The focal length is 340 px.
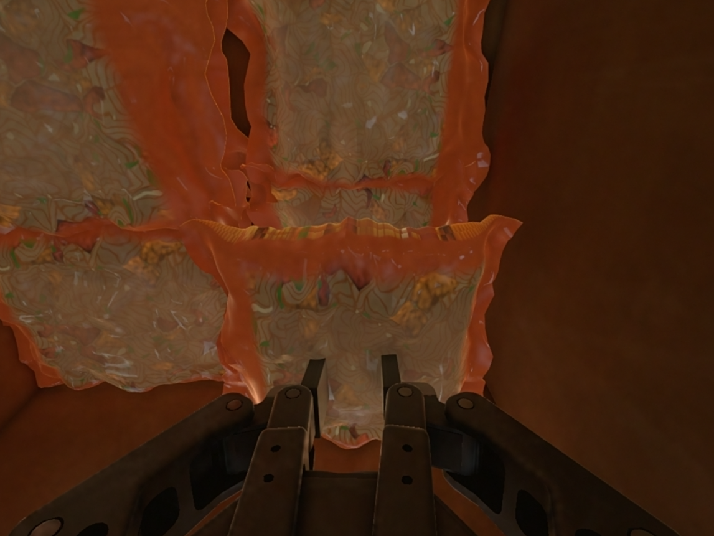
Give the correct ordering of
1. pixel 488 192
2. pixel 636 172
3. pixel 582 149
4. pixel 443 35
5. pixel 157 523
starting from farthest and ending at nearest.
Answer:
pixel 488 192, pixel 443 35, pixel 582 149, pixel 636 172, pixel 157 523

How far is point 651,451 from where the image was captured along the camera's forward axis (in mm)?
110

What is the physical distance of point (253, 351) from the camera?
0.485ft

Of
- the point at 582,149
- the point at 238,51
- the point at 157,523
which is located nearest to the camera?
the point at 157,523

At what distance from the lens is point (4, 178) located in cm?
13.6

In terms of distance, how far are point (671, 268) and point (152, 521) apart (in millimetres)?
164

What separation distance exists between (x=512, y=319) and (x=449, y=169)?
0.319ft

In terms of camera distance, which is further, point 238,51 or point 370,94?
point 238,51

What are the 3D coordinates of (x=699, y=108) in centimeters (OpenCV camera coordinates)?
(9.3, -4.4, 9.1)

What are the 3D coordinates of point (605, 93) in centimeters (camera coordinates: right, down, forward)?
(9.2, -6.5, 12.3)

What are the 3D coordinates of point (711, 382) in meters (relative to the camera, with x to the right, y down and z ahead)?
(0.096, 0.031, 0.091)

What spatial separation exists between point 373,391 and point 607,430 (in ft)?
0.297

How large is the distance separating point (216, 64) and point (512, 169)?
0.559ft

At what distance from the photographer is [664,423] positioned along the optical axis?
0.345 feet

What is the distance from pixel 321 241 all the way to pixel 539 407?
0.139 meters

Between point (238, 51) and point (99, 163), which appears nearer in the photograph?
point (99, 163)

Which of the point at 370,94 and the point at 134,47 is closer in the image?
the point at 134,47

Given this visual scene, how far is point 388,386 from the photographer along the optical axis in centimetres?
12.1

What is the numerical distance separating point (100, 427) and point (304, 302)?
0.170 m

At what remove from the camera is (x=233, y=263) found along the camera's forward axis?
0.431ft

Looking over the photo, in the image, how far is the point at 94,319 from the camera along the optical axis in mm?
176

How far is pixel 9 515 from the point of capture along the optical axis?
0.162 metres

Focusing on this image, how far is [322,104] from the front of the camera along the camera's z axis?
0.569 feet
